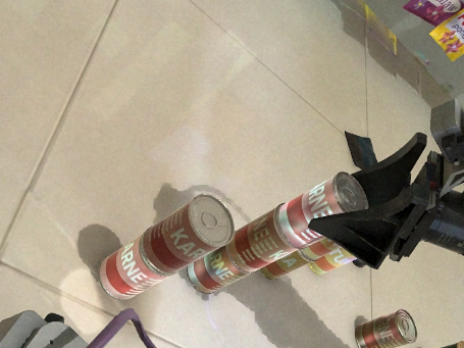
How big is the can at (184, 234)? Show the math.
True size ≈ 9.5 cm
Opposite edges: (144, 257), (229, 210)
Size in the image = √((229 − 144)² + (257 − 210)²) = 97 px
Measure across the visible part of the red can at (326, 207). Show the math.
True size ≈ 9.6 cm
Opposite edges: (281, 233), (361, 188)
Size in the image = √((361 − 281)² + (233 − 188)²) = 92 px
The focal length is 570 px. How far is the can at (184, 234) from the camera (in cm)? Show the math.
Distance = focal length × true size / size in the image = 570 × 9.5 / 97 = 55.8 cm
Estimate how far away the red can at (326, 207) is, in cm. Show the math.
Distance = focal length × true size / size in the image = 570 × 9.6 / 92 = 59.5 cm
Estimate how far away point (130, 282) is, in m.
0.583
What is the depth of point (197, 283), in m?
0.691
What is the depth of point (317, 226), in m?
0.564
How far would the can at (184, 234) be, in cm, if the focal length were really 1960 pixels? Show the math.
Distance = focal length × true size / size in the image = 1960 × 9.5 / 97 = 192.0 cm
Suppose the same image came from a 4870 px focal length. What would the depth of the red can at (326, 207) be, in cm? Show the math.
Distance = focal length × true size / size in the image = 4870 × 9.6 / 92 = 508.2 cm
